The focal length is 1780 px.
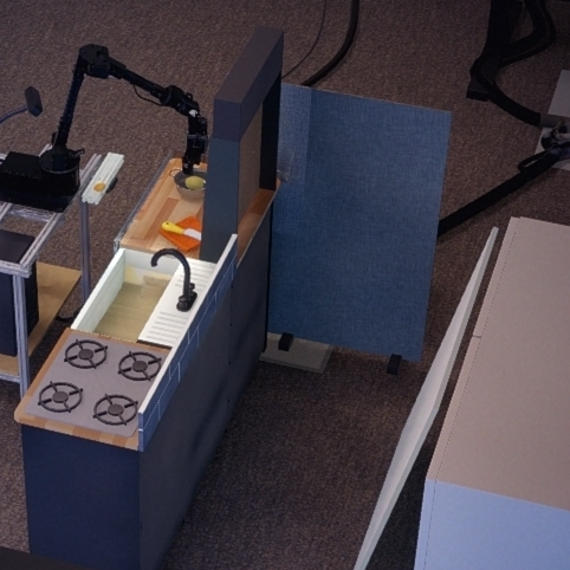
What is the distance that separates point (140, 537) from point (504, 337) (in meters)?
0.893

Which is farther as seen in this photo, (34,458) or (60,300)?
(60,300)

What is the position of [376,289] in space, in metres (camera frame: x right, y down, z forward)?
(0.237, 0.011, 4.587)

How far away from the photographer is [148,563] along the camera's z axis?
12.931 feet

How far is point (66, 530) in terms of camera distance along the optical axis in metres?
3.872

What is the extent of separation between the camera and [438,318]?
4859 millimetres

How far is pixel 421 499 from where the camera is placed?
14.112ft

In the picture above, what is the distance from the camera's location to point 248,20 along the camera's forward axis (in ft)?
20.052

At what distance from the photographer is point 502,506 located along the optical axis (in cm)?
331.3

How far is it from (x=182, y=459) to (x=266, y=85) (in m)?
0.875

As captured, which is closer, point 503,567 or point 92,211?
point 503,567

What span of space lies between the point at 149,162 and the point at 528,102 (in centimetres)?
127.5

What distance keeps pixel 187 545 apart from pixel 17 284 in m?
0.732

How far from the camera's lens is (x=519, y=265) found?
3863 millimetres

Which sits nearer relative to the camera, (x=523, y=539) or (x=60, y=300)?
(x=523, y=539)

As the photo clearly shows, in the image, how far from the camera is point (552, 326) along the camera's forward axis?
3699 millimetres

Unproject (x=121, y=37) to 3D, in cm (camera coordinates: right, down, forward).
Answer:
(-55.2, -83.5, 598.6)
